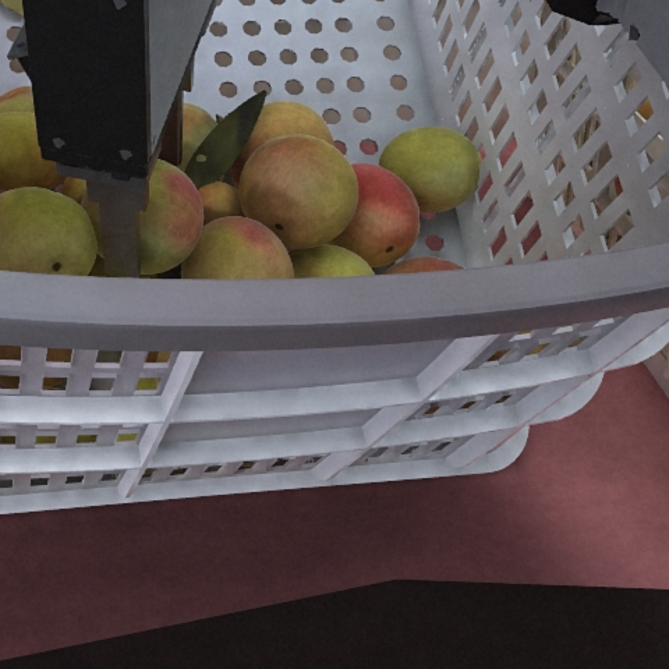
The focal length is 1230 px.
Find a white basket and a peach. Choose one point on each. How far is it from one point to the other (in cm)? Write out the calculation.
White basket: at (258, 389), depth ≈ 46.1 cm
Peach: at (319, 177), depth ≈ 58.9 cm
Gap across the image ≈ 10.4 cm
Depth gap = 58.9 − 46.1 = 12.8 cm
Straight-line distance = √(gap across the image² + depth gap²) = √(10.4² + 12.8²) = 16.5 cm
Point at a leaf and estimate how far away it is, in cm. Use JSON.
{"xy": [239, 134], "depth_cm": 64.1}
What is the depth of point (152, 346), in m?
0.36
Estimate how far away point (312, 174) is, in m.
0.59
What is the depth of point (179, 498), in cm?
61.1
